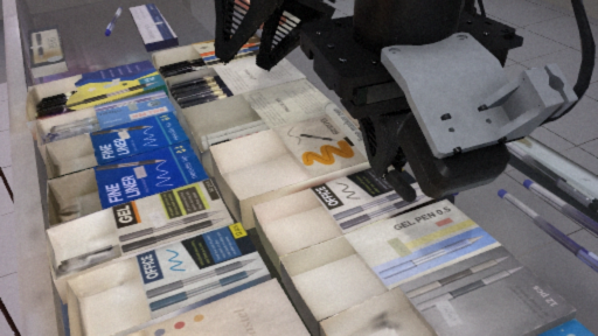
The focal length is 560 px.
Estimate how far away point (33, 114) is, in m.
0.70
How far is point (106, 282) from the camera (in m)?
0.44
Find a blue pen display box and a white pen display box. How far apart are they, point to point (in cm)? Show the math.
Blue pen display box: pixel (83, 154), depth ≈ 62.0 cm
White pen display box: pixel (240, 176), depth ≈ 56.4 cm
Offset in the image plane ≈ 18.1 cm
Depth offset = 62.0 - 56.4 = 5.6 cm
Total distance = √(offset in the image plane² + depth offset²) = √(18.1² + 5.6²) = 18.9 cm
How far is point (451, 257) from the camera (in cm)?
41.0
